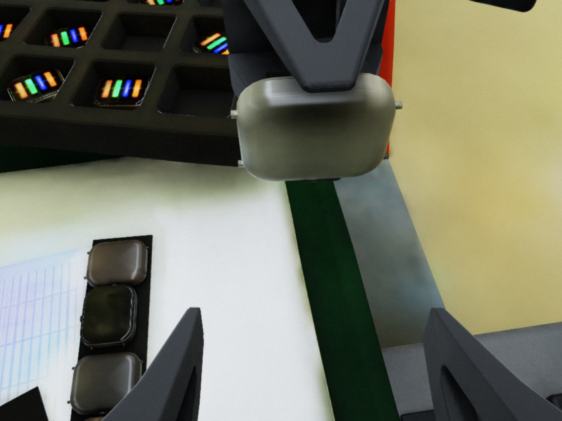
Within 0.02 m, is the end effector aimed at the watch near [270, 149]? no
Which way is the spot at [144, 100] from the fingertips, left or right, and how far? left: 0.117 m
How far are the tips of the gripper jaws from the dark watch near [110, 302]? 0.287 m
Which sits nearest the claw tips: the spot at [280, 175] or the spot at [287, 33]? the spot at [280, 175]
